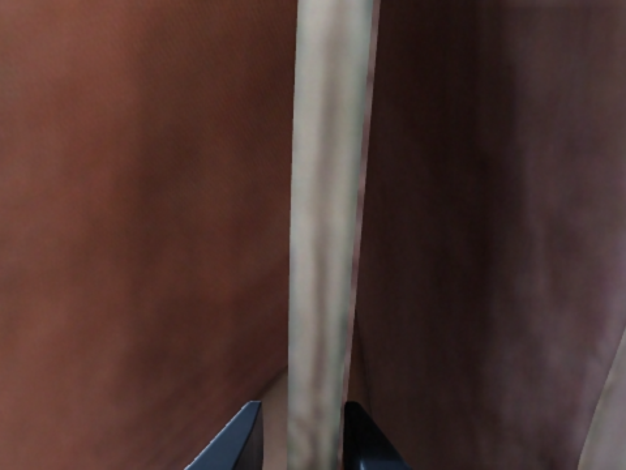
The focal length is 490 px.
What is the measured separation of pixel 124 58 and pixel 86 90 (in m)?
0.01

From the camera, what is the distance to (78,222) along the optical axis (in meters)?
0.17

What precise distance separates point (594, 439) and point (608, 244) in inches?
1.35

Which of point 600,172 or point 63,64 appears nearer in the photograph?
point 600,172

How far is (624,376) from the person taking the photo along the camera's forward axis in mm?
76

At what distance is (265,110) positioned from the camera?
0.21 m

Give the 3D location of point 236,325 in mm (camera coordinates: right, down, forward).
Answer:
(-45, 53, 288)

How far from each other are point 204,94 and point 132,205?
0.05m

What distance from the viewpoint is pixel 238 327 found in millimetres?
290

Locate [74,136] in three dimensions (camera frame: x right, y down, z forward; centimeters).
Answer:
(-7.2, -3.0, 14.9)

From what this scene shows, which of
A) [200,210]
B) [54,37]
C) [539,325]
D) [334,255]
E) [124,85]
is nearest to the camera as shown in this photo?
[334,255]

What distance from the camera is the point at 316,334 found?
0.07 metres

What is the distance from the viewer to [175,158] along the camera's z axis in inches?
7.30

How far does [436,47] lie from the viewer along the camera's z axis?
0.15 m

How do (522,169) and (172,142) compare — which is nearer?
(522,169)

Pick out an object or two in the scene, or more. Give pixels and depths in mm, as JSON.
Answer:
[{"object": "curved plywood panel", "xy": [330, 248], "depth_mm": 64}]

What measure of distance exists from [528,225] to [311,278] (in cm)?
5.4

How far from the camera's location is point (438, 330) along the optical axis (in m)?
0.17
